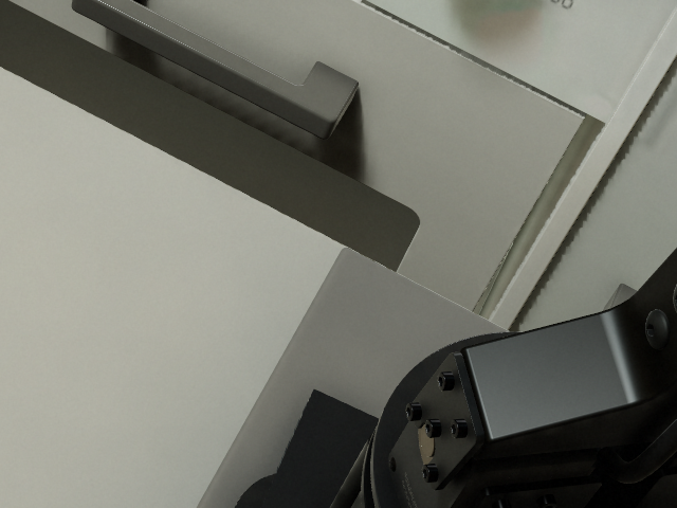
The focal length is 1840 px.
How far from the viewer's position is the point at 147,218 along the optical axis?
623 mm

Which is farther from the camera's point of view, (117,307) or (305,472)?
(117,307)

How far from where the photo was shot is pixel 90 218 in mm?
617

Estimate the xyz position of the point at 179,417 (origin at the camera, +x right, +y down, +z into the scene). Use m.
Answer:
(-0.050, 0.052, 0.580)

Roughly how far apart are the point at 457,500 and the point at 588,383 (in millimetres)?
46

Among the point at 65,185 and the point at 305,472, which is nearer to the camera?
the point at 305,472

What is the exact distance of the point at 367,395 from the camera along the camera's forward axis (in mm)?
597

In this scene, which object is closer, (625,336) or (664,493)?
(625,336)

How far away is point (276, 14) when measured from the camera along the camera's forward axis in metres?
0.745

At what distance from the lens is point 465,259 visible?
0.801m

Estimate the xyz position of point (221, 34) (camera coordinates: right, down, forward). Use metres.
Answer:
(-0.049, -0.091, 0.765)

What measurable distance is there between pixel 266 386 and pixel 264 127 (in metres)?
0.226

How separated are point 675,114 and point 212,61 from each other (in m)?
0.185

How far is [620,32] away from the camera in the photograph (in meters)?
0.684

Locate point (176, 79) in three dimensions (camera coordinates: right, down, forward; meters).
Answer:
(-0.070, -0.075, 0.794)

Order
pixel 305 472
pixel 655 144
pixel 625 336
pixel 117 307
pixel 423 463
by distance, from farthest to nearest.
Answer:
pixel 655 144, pixel 117 307, pixel 305 472, pixel 423 463, pixel 625 336

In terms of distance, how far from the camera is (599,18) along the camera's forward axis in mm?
683

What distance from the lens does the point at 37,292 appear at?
23.35 inches

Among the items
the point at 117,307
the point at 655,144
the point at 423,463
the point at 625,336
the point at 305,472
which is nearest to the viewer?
the point at 625,336

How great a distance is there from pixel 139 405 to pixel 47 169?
0.096 metres

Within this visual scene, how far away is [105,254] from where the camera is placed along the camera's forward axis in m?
0.610

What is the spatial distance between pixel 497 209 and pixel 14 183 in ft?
0.770

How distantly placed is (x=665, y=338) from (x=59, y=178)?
279mm
